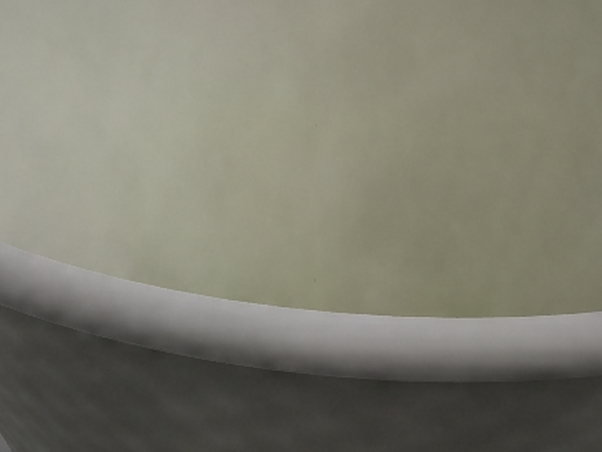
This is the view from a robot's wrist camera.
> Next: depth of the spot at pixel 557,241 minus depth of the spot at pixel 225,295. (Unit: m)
-0.022
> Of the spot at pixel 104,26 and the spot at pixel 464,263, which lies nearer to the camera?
spot at pixel 104,26
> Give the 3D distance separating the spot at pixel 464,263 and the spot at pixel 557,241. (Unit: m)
0.018
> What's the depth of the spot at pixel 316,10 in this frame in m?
0.112
